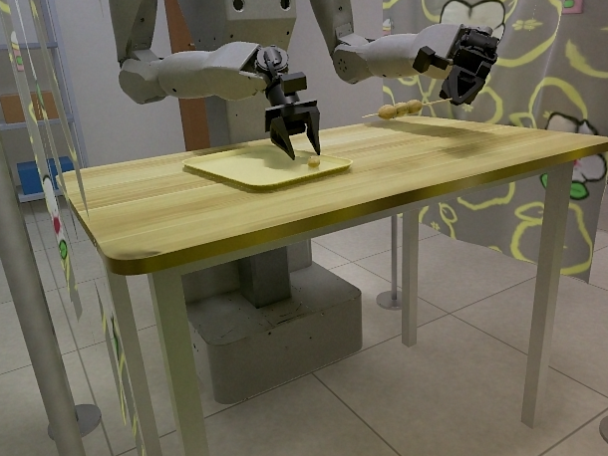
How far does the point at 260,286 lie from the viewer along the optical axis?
1450 millimetres

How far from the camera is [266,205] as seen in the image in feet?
2.417

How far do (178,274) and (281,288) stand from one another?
84.8cm

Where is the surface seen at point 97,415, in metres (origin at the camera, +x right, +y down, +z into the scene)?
(-0.586, 0.532, 1.415)

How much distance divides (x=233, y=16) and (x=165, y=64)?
0.189m

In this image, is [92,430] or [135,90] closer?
[135,90]

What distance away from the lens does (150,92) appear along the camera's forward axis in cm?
121.5

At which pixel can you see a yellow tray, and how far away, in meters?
(250, 166), 0.975 meters

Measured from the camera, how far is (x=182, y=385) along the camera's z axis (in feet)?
2.310

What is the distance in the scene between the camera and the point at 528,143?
102.6 centimetres

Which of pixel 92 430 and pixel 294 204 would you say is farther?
pixel 92 430

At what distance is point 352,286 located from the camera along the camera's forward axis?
1558mm

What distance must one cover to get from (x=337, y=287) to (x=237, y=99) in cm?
70.9

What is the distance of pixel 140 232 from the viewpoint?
2.163 feet

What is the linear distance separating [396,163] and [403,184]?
14.7 centimetres

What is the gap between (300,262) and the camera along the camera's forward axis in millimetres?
1688

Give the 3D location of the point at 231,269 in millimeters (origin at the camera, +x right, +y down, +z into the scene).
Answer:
(-225, 129, 1557)
